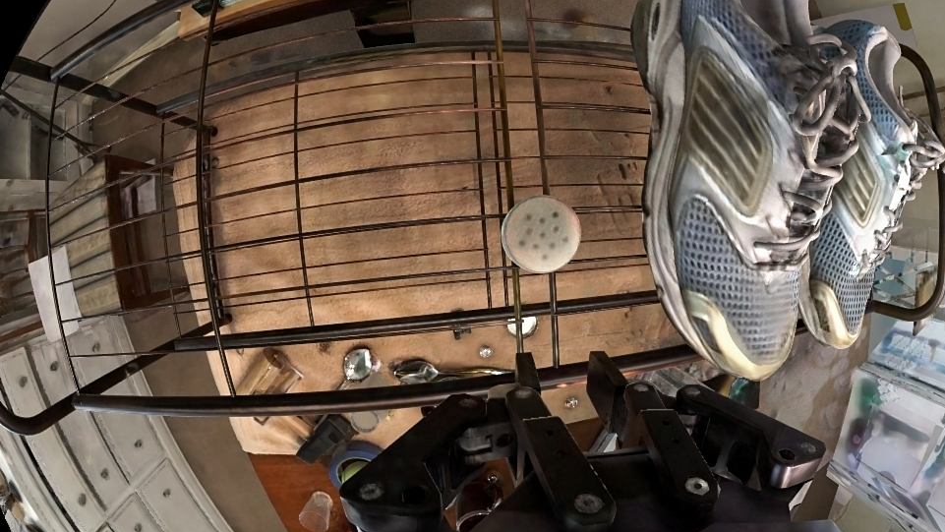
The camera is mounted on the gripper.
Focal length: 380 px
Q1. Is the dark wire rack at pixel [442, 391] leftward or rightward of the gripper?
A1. left

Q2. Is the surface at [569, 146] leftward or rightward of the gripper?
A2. right

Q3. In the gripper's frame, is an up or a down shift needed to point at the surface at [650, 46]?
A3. up

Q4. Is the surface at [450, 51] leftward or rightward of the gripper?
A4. left

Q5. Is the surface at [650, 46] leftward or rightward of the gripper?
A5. right

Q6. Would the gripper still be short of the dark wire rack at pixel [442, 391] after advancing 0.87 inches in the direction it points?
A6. yes

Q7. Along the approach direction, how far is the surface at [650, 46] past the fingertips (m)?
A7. 0.045 metres

